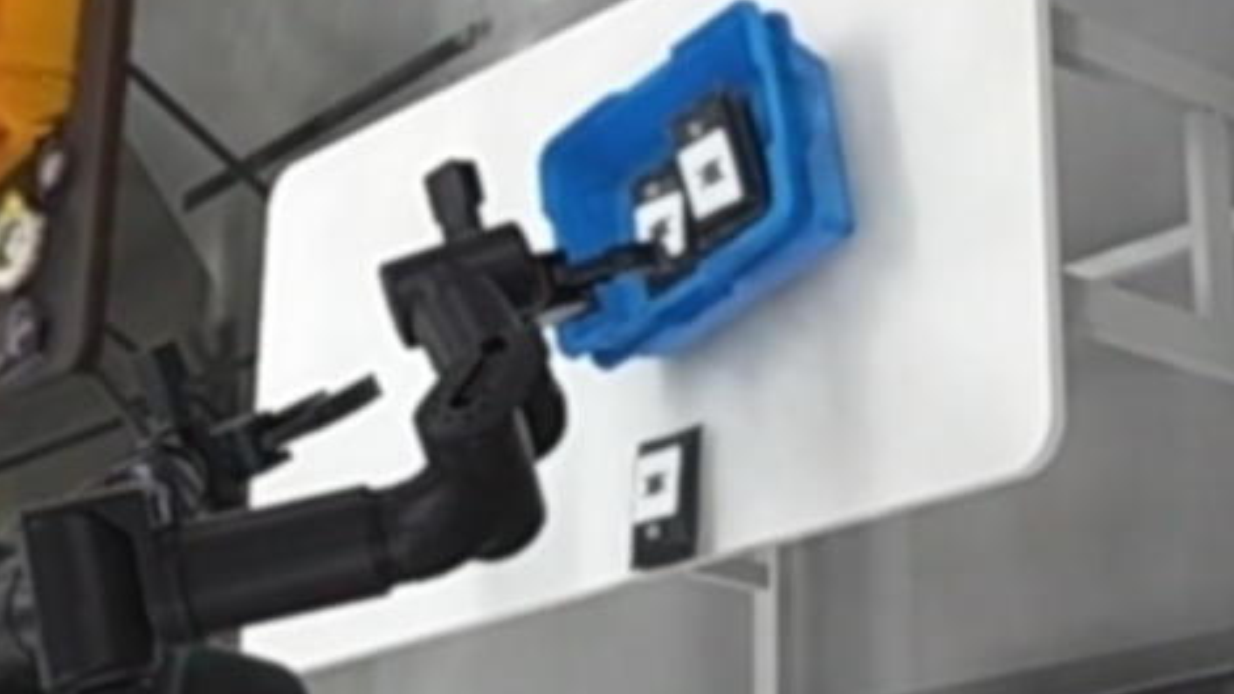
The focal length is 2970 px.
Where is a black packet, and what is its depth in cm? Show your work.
Position in the image: (672, 540)
Edge pixels: (665, 435), (665, 567)
Apparent size = 567 - 435 = 132 px
Physical size ~ 12.8 cm
Distance from the camera = focal length * physical size / apparent size = 2970 * 12.8 / 132 = 288.0 cm
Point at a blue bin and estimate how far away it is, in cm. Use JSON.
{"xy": [666, 339], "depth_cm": 274.8}
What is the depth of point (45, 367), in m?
3.825
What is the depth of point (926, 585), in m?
3.526
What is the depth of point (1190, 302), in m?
3.314
